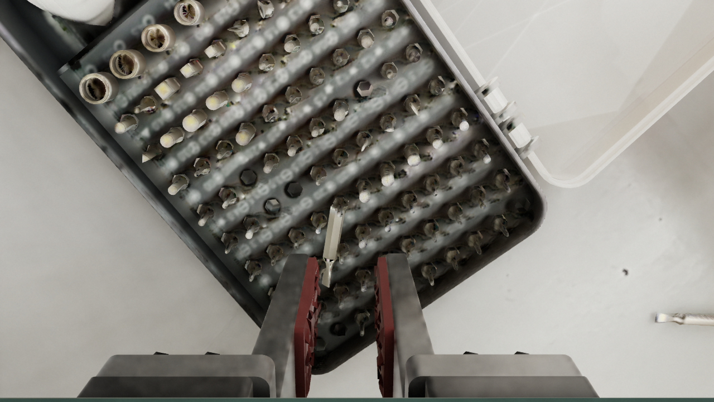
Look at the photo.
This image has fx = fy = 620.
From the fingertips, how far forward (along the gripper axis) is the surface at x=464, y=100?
The surface at x=464, y=100 is 28 millimetres ahead.
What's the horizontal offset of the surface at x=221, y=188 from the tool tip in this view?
Close to 38 millimetres left.
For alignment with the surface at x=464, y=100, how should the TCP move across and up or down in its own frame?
It's 34 millimetres right and 45 millimetres up in the gripper's frame.
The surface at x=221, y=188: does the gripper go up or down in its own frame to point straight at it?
In the gripper's own frame, the vertical direction toward the surface at x=221, y=188 is up.
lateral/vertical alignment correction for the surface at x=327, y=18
That's 6 millimetres left and 68 millimetres up.
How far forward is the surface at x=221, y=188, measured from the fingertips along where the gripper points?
It's 30 millimetres.
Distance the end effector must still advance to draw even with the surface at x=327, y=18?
28 millimetres ahead.
